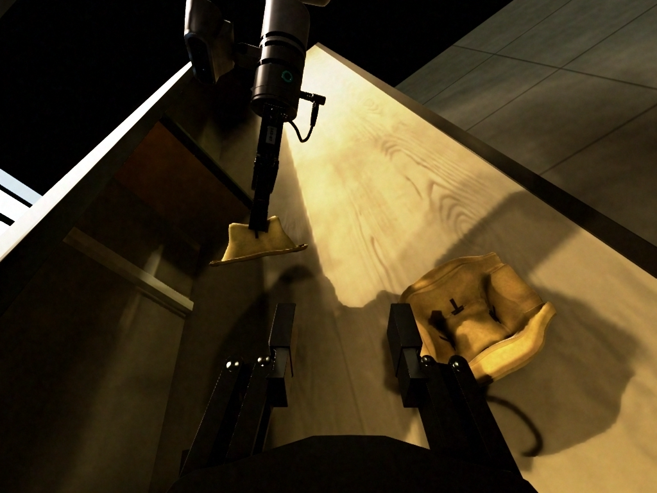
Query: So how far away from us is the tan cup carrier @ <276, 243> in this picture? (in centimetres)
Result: 34.5
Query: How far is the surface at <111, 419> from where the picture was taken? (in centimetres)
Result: 41.8
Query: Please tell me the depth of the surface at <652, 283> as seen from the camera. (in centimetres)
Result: 25.4
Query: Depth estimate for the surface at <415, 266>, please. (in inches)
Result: 15.6
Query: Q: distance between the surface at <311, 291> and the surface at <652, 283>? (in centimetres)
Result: 35.9
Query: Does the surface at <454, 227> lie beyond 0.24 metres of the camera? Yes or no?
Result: yes
